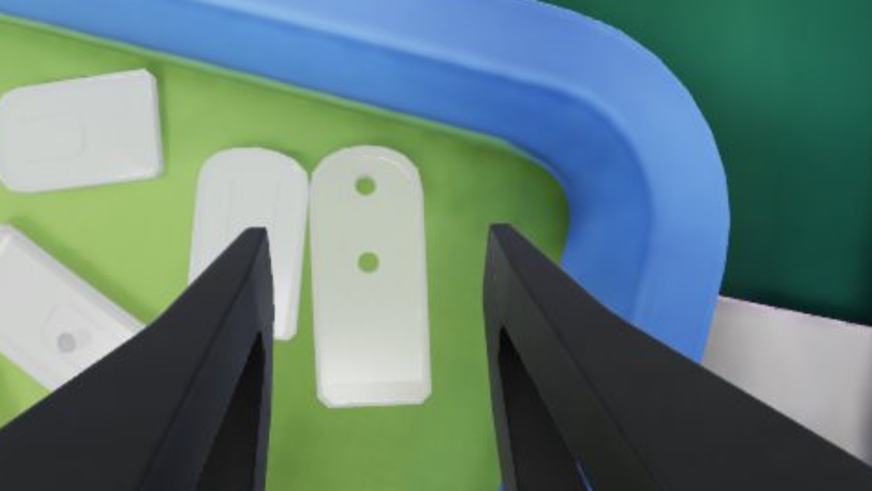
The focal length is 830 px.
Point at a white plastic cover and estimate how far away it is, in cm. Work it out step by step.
Pixel: (365, 335)
Opposite edges: (363, 145), (374, 405)
Apparent size = sqrt((374 - 363)^2 + (405 - 145)^2) = 260 px
Physical size ≈ 4.8 cm
Distance from the camera = focal length * physical size / apparent size = 830 * 4.8 / 260 = 15.3 cm
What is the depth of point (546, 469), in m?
0.096
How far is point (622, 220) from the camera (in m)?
0.146
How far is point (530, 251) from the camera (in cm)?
10.0
